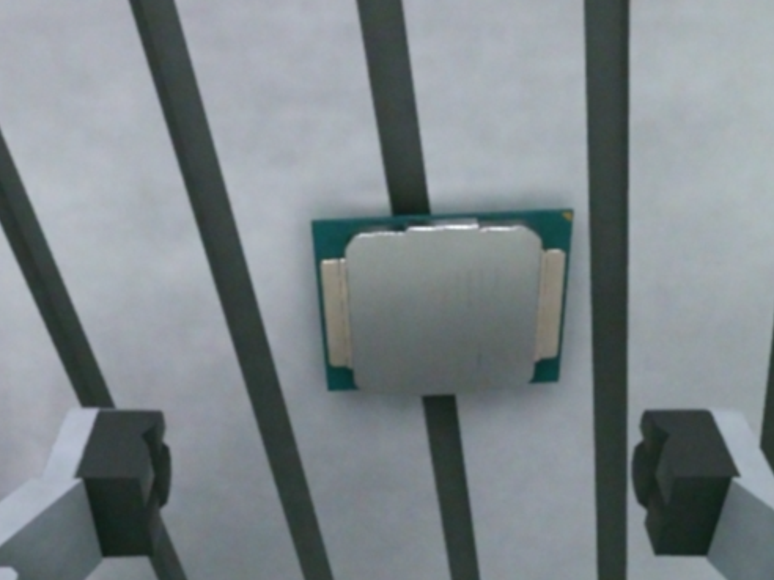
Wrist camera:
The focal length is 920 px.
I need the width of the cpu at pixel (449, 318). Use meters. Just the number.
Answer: 0.053
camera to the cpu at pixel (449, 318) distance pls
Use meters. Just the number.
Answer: 0.197
